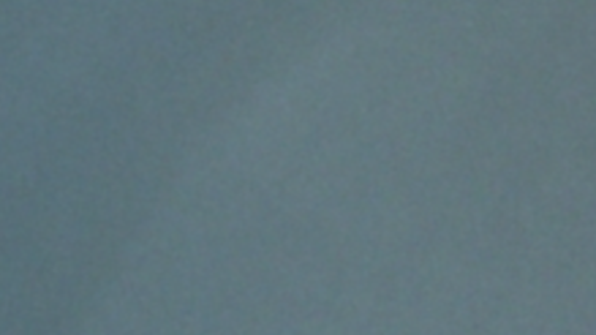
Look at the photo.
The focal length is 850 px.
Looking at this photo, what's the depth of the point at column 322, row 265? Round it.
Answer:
0.12 meters
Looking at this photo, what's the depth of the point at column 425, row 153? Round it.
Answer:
0.10 meters
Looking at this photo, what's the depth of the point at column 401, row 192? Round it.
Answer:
0.11 meters
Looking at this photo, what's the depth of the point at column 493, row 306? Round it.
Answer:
0.14 meters
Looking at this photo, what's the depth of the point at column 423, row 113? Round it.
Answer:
0.10 meters
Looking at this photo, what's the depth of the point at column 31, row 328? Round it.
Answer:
0.07 meters
